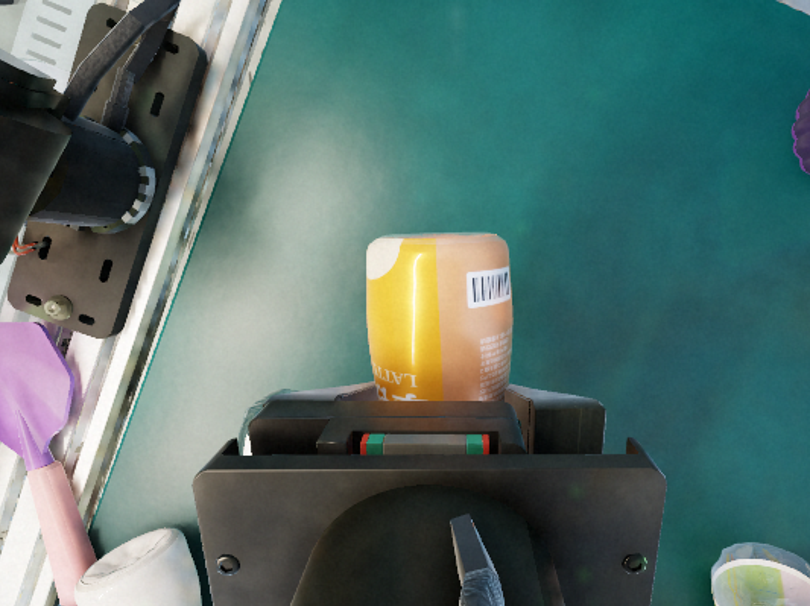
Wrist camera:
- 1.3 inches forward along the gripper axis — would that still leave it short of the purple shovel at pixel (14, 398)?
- yes
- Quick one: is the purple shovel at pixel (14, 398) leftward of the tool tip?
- yes
